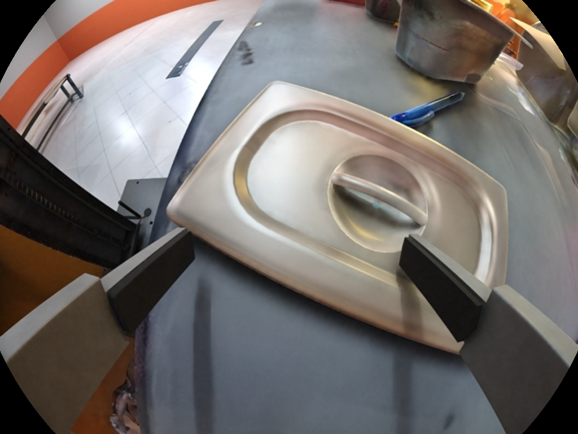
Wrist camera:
Camera-to-blue pen at column 412, row 117 range? Answer: Roughly 4.9 in.
Camera-to-steel pan at column 454, row 46 range? Answer: Roughly 4.5 in.
Camera-to-point at column 150, row 125 range? Answer: Roughly 49.4 in.
Camera-to-point at column 189, row 142 range? Answer: Roughly 5.0 in.
Camera-to-point at column 254, row 185 range? Answer: Roughly 4.0 in.
Camera-to-point at column 341, row 254 range? Answer: Roughly 3.4 in.
Looking at this photo, what's the depth of the point at column 345, row 379? Answer: 3.0 in or so.
From where this photo was taken, how far away is the point at column 232, row 89? Answer: The camera is 5.8 in from the point at column 232, row 89.
